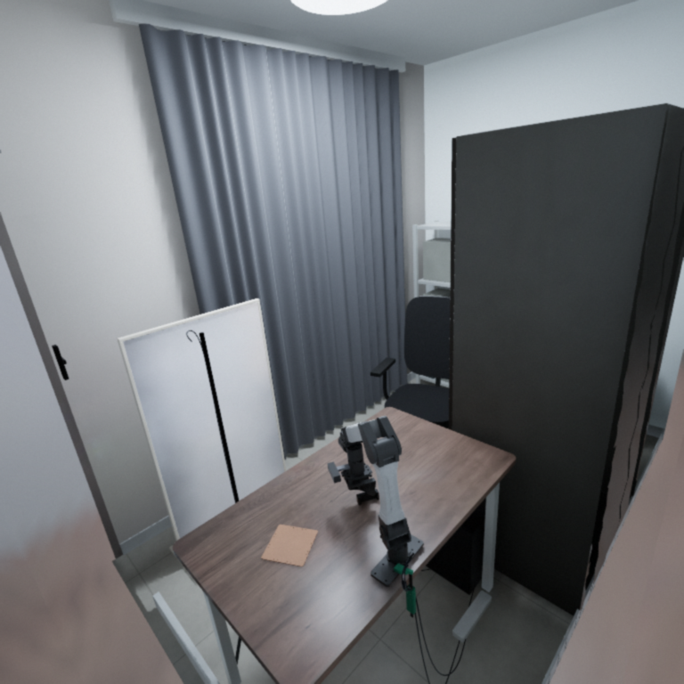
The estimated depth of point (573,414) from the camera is 1.54 metres.
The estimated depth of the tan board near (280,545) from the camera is 1.40 metres.
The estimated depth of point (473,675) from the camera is 1.66 metres.
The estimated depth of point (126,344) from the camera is 1.82 metres.
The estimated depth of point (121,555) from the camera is 2.37 metres.
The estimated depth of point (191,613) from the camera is 2.01 metres.
